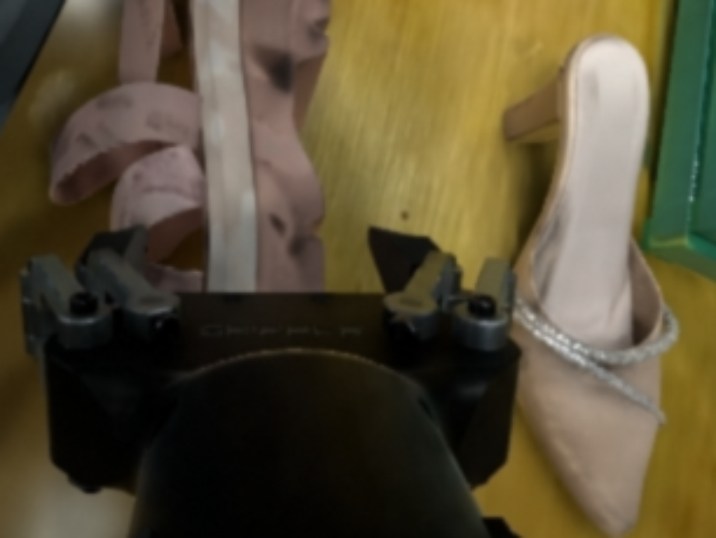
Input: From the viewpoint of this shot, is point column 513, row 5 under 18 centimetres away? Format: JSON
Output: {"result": false}
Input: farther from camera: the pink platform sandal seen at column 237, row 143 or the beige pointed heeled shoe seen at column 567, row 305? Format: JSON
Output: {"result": "beige pointed heeled shoe"}
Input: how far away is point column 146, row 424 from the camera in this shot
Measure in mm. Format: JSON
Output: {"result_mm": 98}
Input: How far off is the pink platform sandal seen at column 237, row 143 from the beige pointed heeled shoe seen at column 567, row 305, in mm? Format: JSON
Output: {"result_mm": 234}
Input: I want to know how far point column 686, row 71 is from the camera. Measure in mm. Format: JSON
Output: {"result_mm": 447}
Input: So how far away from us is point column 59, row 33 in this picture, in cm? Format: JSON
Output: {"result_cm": 27.8}
